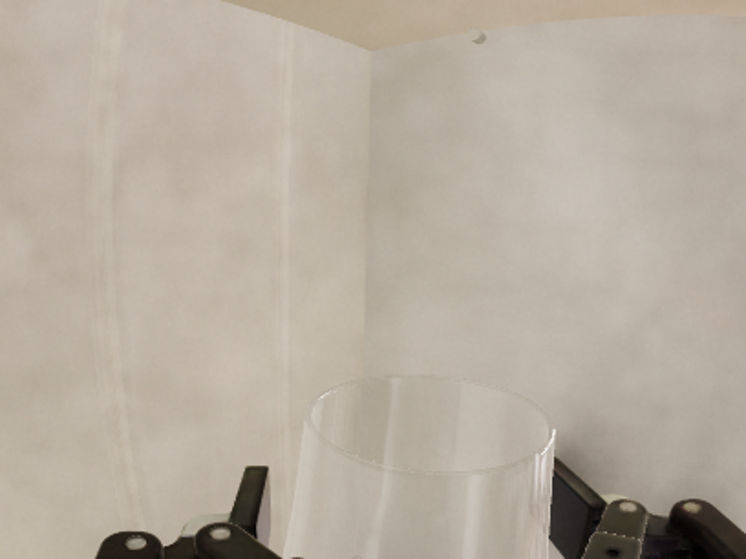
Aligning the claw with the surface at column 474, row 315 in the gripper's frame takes 3 centimeters right and 5 centimeters up.
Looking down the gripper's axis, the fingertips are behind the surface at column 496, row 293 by 1 centimeter.
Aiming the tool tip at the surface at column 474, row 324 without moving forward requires 3 centimeters right and 5 centimeters up.
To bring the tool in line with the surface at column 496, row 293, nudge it right.
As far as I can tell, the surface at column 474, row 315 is 18 centimeters from the camera.
